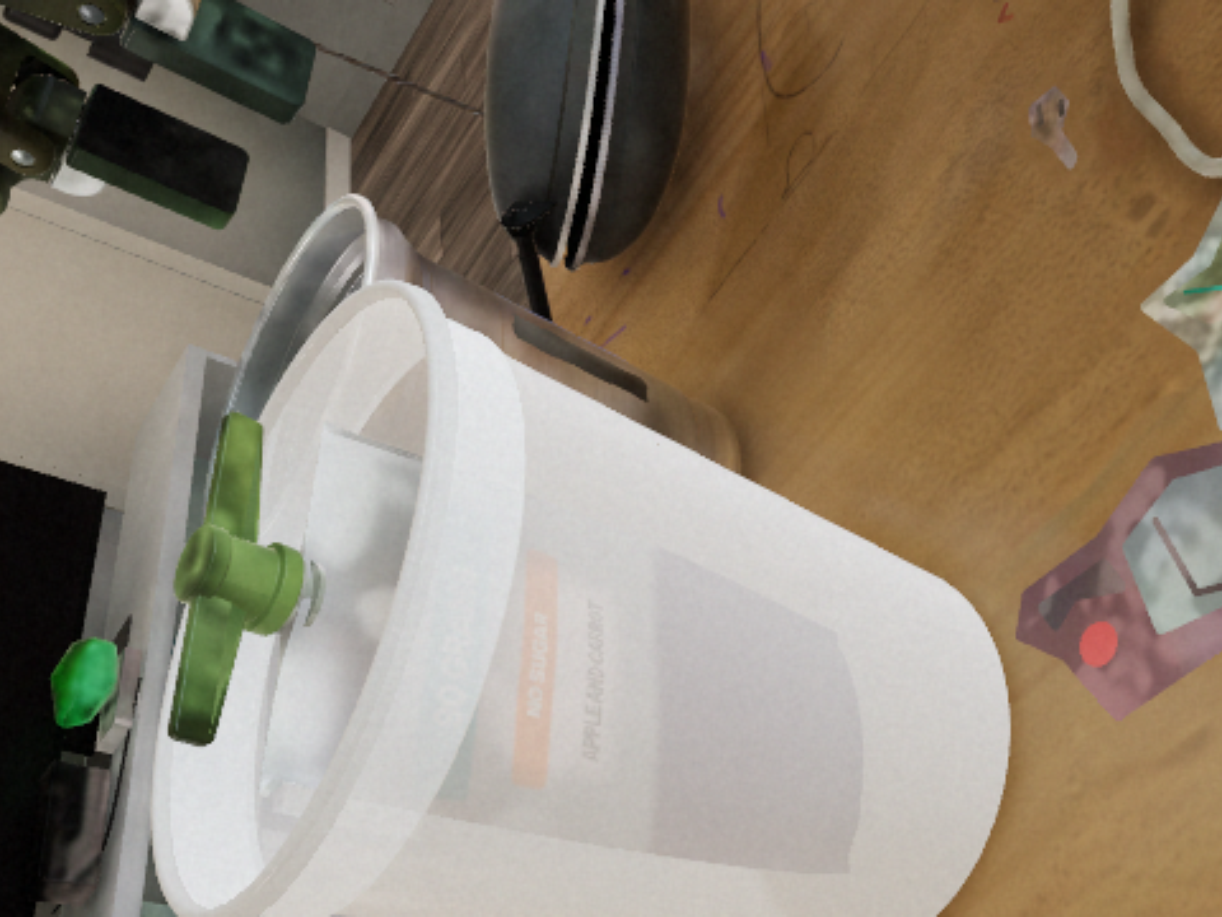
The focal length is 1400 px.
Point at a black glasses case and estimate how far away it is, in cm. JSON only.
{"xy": [617, 110], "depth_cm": 45.4}
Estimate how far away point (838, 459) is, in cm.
35.8
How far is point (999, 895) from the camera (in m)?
0.271
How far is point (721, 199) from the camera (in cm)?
45.3
